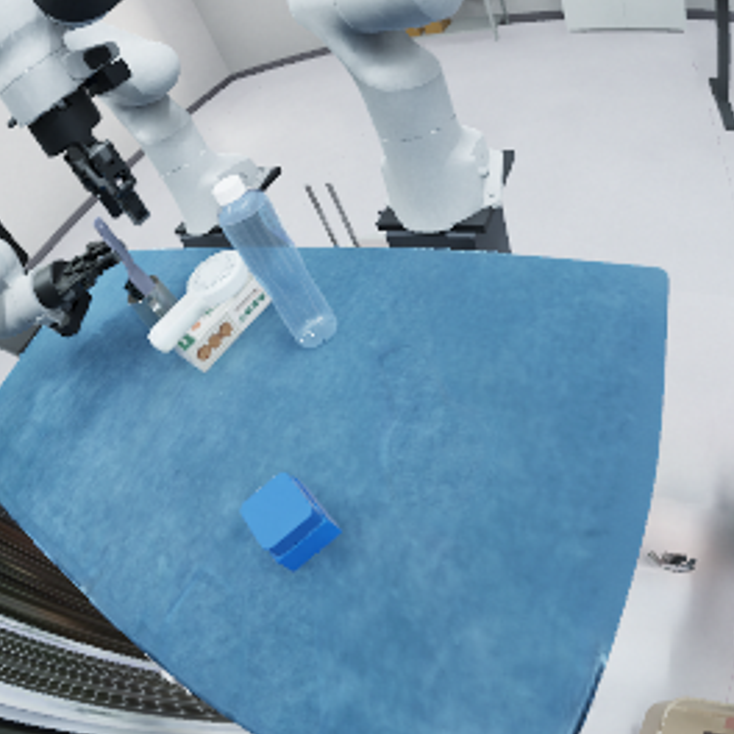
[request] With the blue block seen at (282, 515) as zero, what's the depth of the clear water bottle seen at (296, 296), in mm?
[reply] approx. 135 millimeters
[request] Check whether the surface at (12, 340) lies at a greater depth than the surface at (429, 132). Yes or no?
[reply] yes
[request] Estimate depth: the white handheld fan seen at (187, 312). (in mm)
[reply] approx. 642 millimeters
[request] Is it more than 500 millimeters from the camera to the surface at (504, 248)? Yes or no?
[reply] yes
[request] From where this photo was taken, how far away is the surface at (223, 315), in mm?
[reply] approx. 655 millimeters
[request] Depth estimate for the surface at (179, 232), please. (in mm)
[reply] approx. 965 millimeters
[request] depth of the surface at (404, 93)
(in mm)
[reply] approx. 522 millimeters
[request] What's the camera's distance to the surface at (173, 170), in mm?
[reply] approx. 820 millimeters
